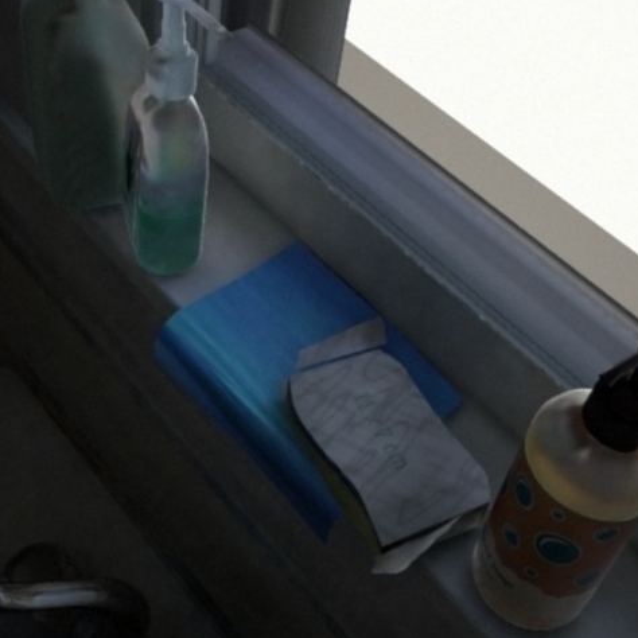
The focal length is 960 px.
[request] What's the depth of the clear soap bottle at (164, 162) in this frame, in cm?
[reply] 54.9cm
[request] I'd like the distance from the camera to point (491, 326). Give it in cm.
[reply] 53.4cm
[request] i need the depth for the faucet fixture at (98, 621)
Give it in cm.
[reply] 57.8cm
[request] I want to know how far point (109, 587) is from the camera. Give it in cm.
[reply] 58.2cm
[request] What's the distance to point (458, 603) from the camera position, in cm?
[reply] 48.0cm
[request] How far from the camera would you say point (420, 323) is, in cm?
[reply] 58.3cm
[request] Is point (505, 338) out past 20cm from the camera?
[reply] yes
